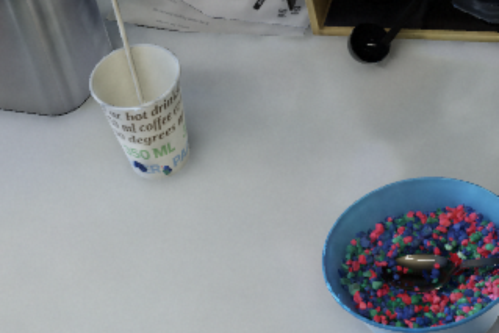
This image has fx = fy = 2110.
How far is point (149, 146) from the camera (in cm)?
200.6
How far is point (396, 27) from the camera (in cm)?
207.5
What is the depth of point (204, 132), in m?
2.078
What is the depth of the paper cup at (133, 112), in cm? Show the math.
True size ≈ 7.4 cm
Endpoints: (106, 115), (183, 108)
Size in the image = sqrt((183 - 106)^2 + (115 - 108)^2) = 77 px
Distance = focal length * true size / size in the image = 2110 * 7.4 / 77 = 202.8 cm
